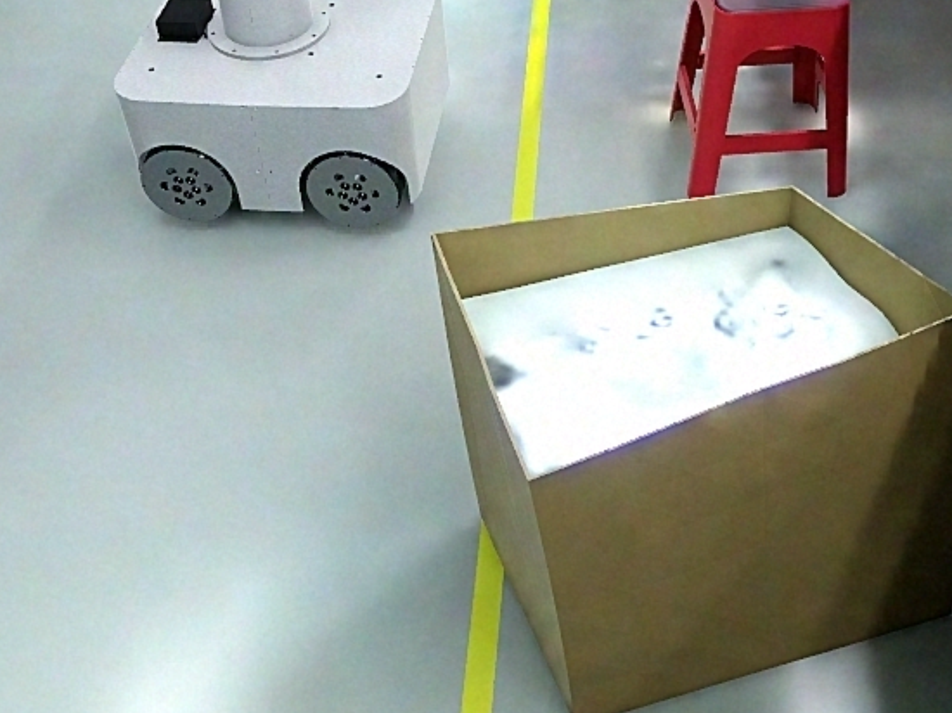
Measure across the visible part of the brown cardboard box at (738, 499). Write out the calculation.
Physical size: about 68.8 cm
Edges: (691, 199), (765, 669)
Size in the image = sqrt((765 - 691)^2 + (669 - 199)^2) = 476 px
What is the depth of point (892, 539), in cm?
174.1
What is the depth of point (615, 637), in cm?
167.1
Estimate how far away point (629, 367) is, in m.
1.646
